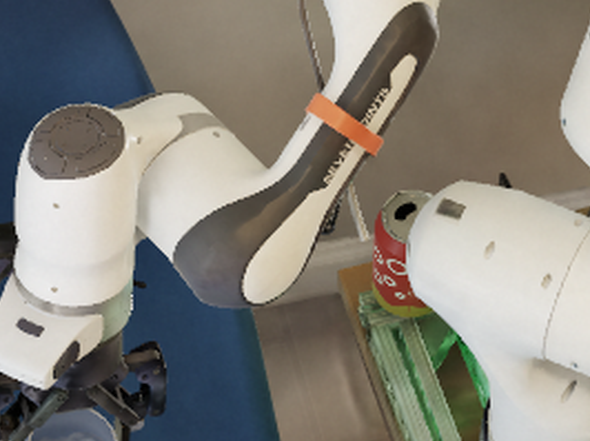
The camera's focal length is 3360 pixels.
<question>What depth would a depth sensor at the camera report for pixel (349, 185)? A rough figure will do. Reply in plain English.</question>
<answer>2.4 meters from the camera.</answer>
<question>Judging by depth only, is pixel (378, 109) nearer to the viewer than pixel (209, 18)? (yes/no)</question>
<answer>yes</answer>
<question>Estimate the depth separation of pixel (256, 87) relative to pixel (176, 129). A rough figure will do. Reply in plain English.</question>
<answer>The gap is 1.1 meters.</answer>
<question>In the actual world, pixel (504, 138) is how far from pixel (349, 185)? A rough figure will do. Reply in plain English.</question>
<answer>Close to 1.3 meters.</answer>
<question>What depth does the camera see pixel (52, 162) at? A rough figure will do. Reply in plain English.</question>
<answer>Somewhere near 2.4 meters.</answer>
